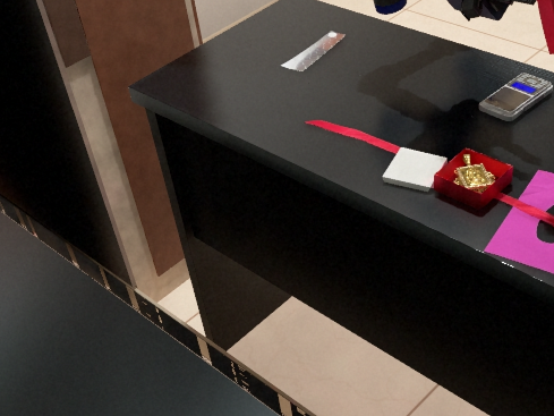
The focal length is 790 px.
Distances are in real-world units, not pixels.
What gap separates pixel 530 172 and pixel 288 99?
43.0 centimetres

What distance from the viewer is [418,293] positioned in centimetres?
119.2

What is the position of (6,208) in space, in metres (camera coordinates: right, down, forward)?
(-0.812, 0.001, 2.382)

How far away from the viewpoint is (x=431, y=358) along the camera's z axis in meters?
1.263

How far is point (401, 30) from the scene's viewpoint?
4.869 feet

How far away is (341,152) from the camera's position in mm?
1206

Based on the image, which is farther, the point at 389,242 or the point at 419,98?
the point at 419,98

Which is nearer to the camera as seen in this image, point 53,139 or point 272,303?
point 53,139

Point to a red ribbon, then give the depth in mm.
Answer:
[346, 130], 1246 mm

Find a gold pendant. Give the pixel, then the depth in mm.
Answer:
(474, 179), 1083 mm

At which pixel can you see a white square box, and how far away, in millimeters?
(408, 171), 1133 millimeters

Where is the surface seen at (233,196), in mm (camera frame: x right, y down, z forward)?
(-78, -20, 1441)

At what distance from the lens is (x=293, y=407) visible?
165.3 cm

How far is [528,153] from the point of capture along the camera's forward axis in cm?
115.0

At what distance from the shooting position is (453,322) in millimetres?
1168

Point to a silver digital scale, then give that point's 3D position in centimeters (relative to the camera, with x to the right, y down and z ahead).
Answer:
(503, 103), at (35.1, -16.1, 122.6)

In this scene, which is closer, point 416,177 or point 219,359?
point 416,177

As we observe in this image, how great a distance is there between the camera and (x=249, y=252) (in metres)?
1.512

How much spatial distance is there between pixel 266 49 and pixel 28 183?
0.915 meters

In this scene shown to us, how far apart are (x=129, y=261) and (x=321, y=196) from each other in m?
0.818

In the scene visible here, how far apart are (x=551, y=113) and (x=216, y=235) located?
2.222 feet
